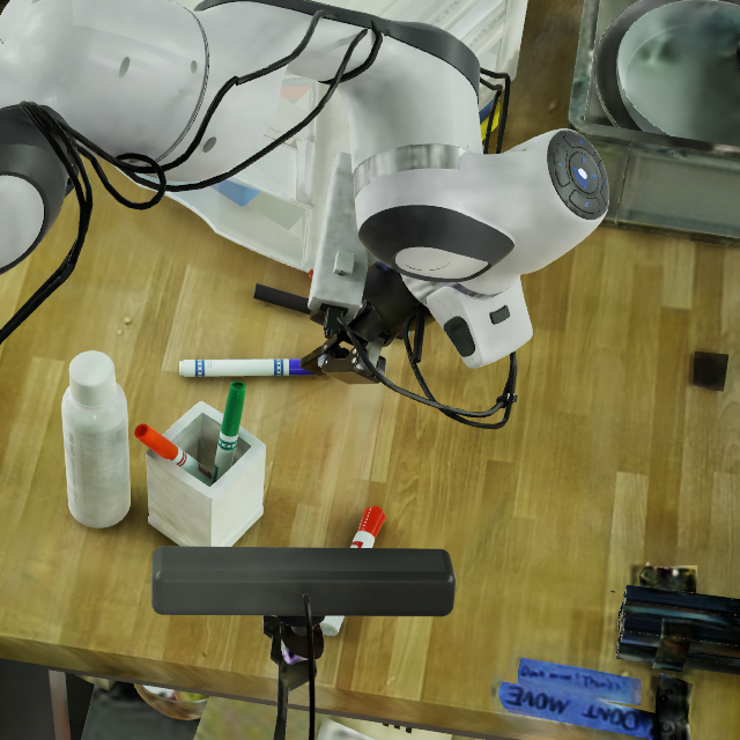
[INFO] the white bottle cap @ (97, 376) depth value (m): 1.72
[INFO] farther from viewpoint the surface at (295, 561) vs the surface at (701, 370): surface at (701, 370)
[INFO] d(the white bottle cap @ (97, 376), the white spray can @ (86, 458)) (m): 0.09
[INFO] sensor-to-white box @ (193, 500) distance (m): 1.78
